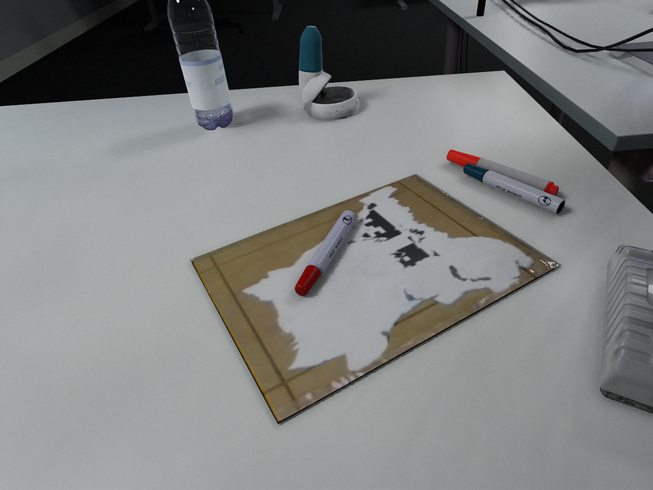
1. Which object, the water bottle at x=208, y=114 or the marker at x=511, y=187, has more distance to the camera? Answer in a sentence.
Looking at the water bottle at x=208, y=114 and the marker at x=511, y=187, the one further back is the water bottle.
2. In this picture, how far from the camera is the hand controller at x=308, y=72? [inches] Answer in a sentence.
The z-distance from the camera to the hand controller at x=308, y=72 is 26.7 in.
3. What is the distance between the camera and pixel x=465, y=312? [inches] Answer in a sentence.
Judging by eye, pixel x=465, y=312 is 14.2 in from the camera.
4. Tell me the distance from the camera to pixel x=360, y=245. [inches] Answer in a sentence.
Judging by eye, pixel x=360, y=245 is 17.2 in from the camera.
